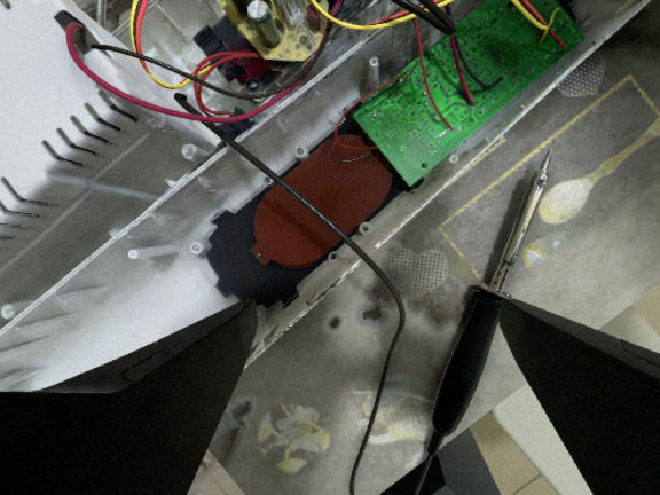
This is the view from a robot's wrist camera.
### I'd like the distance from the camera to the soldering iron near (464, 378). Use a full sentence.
In this image, the depth of the soldering iron near (464, 378) is roughly 19.9 cm.

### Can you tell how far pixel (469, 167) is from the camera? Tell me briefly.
The distance from the camera to pixel (469, 167) is 21.0 cm.

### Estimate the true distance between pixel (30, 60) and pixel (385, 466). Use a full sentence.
The vector from pixel (30, 60) to pixel (385, 466) has a length of 31.5 cm.

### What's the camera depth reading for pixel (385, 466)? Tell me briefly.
The scene depth at pixel (385, 466) is 23.6 cm.

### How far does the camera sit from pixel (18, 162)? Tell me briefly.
The distance between the lens and pixel (18, 162) is 13.8 cm.

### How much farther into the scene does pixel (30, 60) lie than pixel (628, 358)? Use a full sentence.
Behind pixel (628, 358), at a greater camera distance, sits pixel (30, 60), by 7.8 cm.

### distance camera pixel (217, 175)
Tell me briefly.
From the lens, pixel (217, 175) is about 18.6 cm away.

